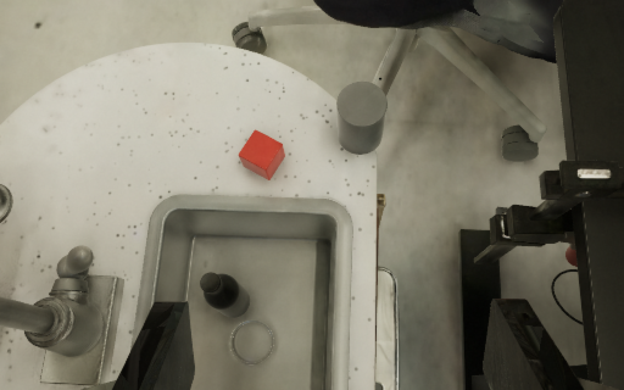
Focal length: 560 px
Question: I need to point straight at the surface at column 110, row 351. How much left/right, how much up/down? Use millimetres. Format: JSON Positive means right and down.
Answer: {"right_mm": -177, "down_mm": 221}

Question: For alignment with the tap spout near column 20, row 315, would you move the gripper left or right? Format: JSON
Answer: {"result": "left"}

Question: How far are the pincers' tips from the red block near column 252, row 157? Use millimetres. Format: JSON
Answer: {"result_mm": 372}

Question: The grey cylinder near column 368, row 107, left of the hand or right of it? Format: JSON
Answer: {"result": "right"}

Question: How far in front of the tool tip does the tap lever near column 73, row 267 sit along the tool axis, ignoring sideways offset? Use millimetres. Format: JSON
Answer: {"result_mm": 252}

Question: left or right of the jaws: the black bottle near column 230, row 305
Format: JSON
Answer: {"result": "left"}

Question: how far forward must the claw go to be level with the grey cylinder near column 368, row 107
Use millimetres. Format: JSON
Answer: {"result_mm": 351}

